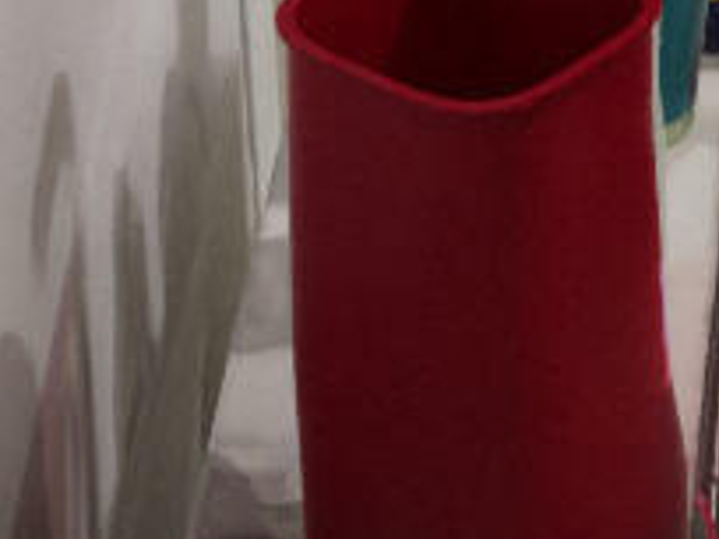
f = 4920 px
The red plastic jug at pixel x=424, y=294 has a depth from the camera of 1.42 m.
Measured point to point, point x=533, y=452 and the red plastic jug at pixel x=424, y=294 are 0.06 m apart.
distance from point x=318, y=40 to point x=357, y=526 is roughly 0.15 m
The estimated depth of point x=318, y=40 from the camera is 1.44 m.
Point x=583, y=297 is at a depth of 1.43 m.
